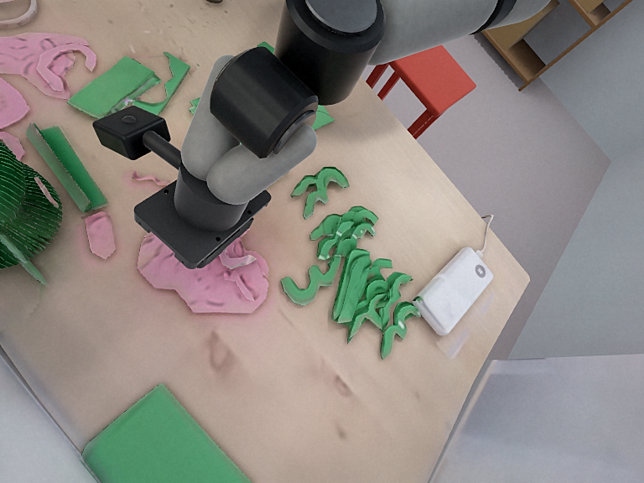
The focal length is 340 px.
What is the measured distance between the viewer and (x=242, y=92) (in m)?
0.202

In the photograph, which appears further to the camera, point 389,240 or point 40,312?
point 389,240

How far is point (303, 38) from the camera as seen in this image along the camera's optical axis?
195mm

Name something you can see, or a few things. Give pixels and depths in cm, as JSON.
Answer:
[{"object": "green pleated paper animal", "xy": [38, 197], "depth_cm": 31.4}, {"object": "green offcut", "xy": [179, 66], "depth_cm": 47.4}]

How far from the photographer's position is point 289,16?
193 millimetres

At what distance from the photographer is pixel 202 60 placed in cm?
49.7

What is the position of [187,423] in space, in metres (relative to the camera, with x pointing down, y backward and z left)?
(0.181, -0.335, 0.134)

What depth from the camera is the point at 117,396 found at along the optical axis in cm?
32.5

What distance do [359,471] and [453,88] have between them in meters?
1.277

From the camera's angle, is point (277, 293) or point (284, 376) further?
point (277, 293)

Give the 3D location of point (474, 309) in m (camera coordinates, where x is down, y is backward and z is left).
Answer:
(0.109, -0.536, -0.242)

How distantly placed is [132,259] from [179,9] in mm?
398

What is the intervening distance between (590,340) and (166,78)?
5.141 feet

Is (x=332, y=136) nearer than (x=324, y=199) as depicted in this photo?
No

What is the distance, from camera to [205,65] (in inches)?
19.52

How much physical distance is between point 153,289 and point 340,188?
0.958 ft

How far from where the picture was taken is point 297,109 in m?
0.205

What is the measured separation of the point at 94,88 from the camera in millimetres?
410
